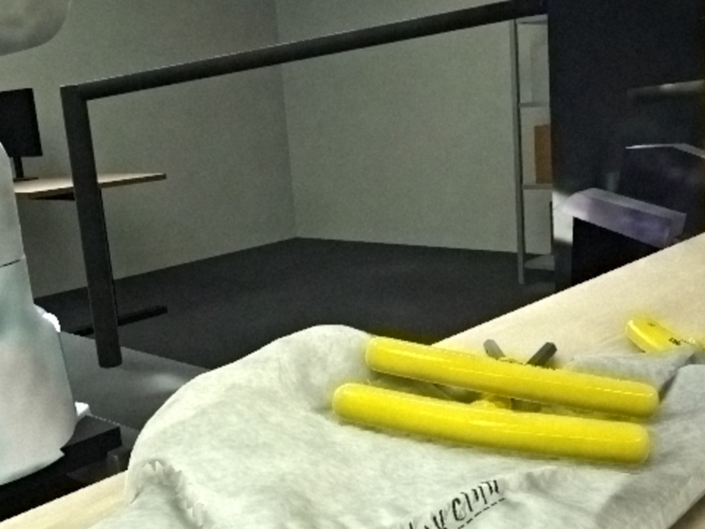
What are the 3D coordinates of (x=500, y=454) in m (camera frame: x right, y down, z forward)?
(0.058, 0.075, 0.335)

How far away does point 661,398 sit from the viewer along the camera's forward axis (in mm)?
385

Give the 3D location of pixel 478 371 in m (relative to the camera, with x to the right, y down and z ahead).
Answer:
(0.054, 0.046, 0.365)

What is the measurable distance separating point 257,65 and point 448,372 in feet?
2.06

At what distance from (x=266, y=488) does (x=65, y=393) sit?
38.4 cm

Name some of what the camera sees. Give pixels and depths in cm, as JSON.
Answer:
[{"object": "large yellow-handled wrench", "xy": [642, 331], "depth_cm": 51.8}, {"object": "yellow handled wrench", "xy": [561, 441], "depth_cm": 32.7}]

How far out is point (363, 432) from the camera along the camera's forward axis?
34.0cm

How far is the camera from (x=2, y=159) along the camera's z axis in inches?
22.55

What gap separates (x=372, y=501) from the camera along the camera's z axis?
299mm

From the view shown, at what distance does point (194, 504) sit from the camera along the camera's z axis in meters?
0.29

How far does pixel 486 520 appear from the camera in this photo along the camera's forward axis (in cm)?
28.2

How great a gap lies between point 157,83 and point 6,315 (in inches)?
17.27

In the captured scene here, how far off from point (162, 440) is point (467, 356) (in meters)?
0.13

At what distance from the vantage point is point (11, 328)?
0.57 m

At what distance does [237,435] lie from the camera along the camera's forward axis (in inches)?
13.00
